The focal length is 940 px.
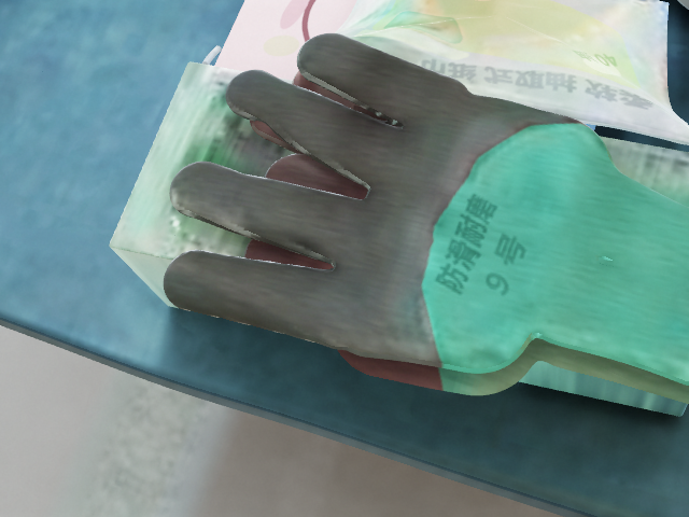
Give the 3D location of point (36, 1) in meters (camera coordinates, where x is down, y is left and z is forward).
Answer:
(-0.155, 0.186, 0.567)

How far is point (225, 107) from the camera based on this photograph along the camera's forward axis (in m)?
0.42

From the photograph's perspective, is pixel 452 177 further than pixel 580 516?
No

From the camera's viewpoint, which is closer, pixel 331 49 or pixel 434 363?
pixel 434 363

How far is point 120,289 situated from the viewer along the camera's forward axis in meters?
0.47

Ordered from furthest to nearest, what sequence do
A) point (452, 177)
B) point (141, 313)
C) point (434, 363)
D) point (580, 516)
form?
point (141, 313) > point (580, 516) > point (452, 177) > point (434, 363)

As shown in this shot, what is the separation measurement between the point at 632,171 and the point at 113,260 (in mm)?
259

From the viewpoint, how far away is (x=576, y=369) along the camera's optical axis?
0.33 m

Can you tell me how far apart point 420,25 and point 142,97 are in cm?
18.1

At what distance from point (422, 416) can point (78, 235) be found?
0.21 meters

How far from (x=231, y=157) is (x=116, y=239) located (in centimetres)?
6.0

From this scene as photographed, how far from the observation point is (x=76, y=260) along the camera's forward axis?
1.592 ft

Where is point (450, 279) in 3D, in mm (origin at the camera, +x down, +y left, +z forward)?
(8, -39, 344)

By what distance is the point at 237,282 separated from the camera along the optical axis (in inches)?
14.47

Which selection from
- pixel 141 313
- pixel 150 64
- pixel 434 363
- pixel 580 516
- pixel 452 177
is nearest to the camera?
pixel 434 363

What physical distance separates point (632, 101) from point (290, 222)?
0.14 m

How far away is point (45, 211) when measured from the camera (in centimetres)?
50.2

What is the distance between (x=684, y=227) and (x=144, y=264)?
0.22 m

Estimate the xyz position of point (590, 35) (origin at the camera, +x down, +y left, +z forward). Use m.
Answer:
(-0.097, -0.107, 0.407)

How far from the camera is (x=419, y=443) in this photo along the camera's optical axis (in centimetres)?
41.2

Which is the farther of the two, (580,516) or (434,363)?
(580,516)

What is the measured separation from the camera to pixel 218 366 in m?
0.45

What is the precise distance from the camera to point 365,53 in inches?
15.58
